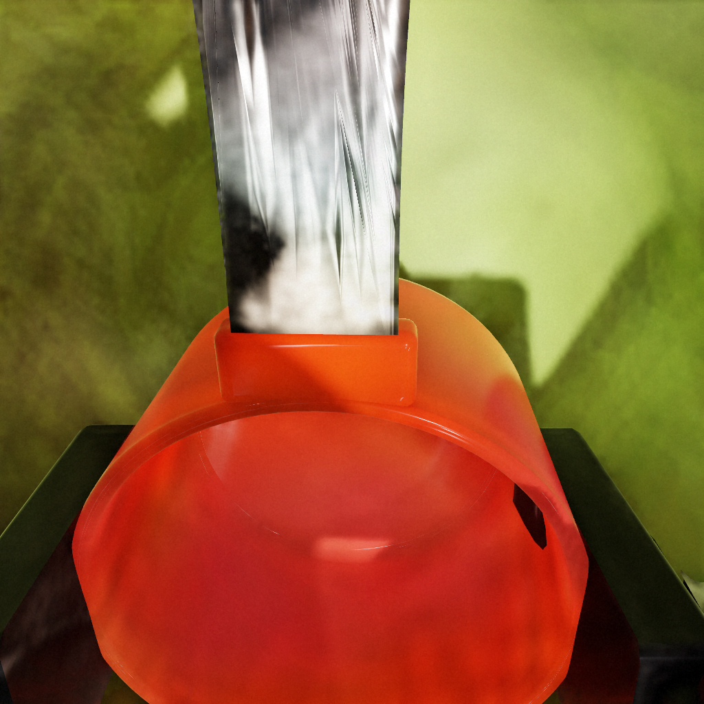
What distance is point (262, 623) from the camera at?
The range from the camera to point (262, 623) is 9.2 centimetres.
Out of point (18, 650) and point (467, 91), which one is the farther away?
Between point (18, 650) and point (467, 91), the one lying at greater depth is point (467, 91).
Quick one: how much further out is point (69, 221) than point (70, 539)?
The camera's distance to point (69, 221) is greater than its distance to point (70, 539) by 5.3 centimetres.
